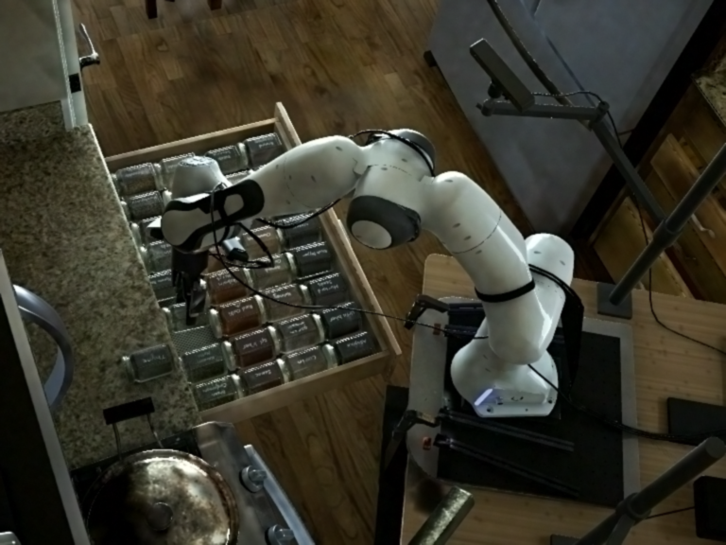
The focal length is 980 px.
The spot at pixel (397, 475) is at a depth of 2.72m.
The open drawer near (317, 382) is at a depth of 2.04m.
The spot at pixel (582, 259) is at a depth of 3.32m.
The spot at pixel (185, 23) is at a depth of 3.57m.
